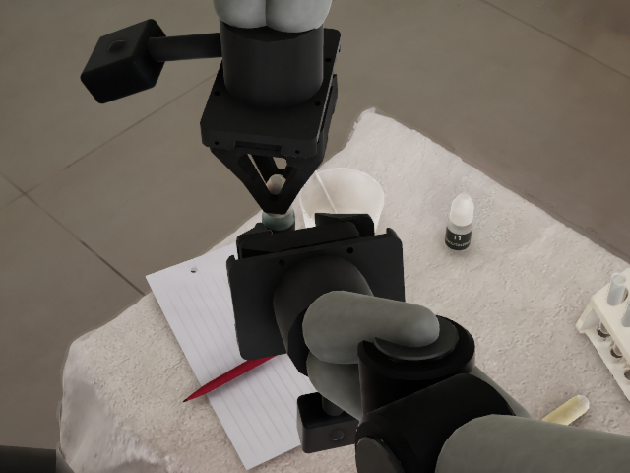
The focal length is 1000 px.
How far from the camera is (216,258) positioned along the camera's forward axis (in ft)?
2.779

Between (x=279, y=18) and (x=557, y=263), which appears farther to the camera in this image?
(x=557, y=263)

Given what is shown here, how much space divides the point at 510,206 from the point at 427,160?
0.091 metres

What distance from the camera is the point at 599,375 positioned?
0.775 metres

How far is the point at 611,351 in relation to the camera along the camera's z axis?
31.11 inches

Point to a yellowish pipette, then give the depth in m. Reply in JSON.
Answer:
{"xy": [579, 407], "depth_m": 0.739}

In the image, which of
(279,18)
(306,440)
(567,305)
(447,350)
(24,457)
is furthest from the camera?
(567,305)

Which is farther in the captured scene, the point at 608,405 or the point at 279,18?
the point at 608,405

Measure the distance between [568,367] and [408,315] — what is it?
34.0cm

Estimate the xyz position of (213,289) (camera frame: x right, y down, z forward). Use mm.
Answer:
(-84, 43, 826)

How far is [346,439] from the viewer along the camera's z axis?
0.627 metres

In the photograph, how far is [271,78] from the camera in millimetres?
541

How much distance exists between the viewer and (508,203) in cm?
89.7

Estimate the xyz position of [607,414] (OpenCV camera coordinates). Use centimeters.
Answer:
(21.9, 13.3, 75.2)

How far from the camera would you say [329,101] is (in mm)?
570

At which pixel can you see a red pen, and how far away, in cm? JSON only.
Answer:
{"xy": [256, 363], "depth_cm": 77.2}

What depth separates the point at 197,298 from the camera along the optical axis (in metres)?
0.821

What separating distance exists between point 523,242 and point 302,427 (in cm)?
33.8

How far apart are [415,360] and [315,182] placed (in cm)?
38.1

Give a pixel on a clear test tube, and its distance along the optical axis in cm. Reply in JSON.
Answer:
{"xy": [615, 293], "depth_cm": 75.3}
